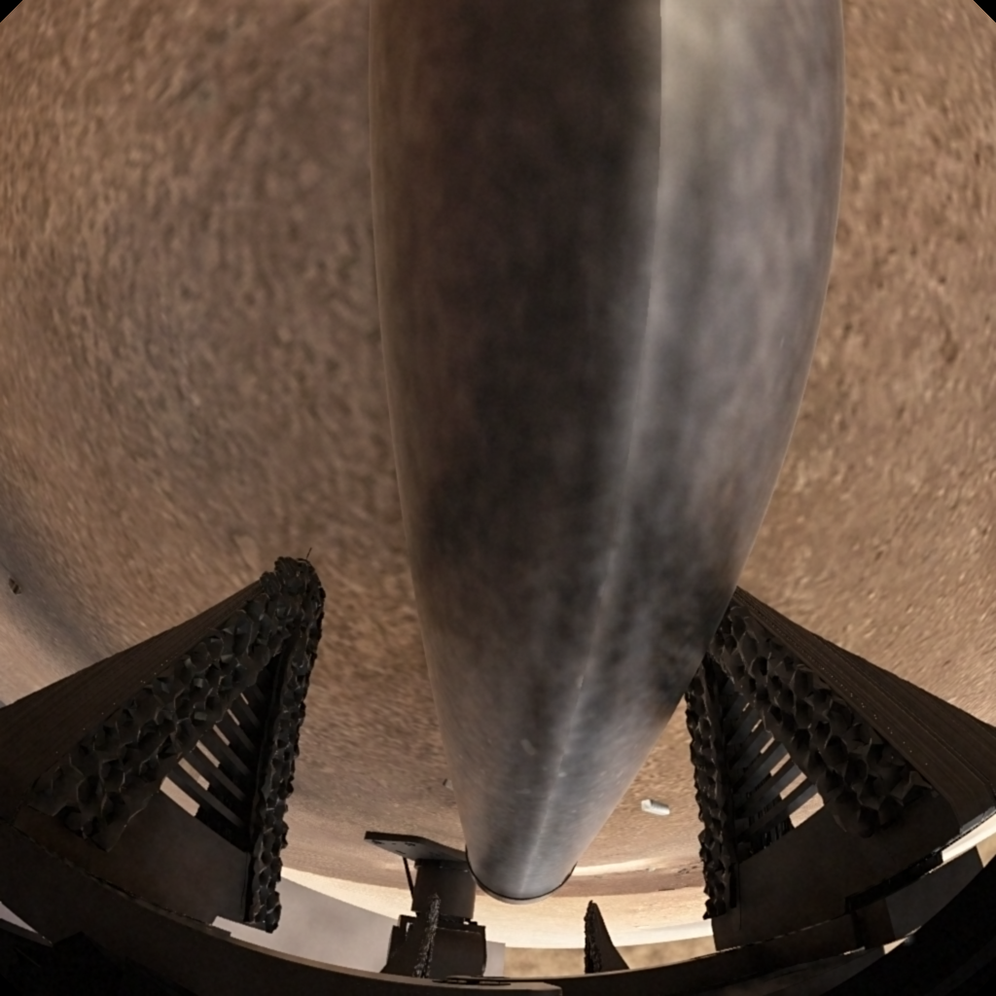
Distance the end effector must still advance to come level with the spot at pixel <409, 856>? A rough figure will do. 4 centimetres
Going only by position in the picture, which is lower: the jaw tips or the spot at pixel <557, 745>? The spot at pixel <557, 745>
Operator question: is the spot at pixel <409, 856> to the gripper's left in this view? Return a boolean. True
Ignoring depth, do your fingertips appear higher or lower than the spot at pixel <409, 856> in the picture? Higher
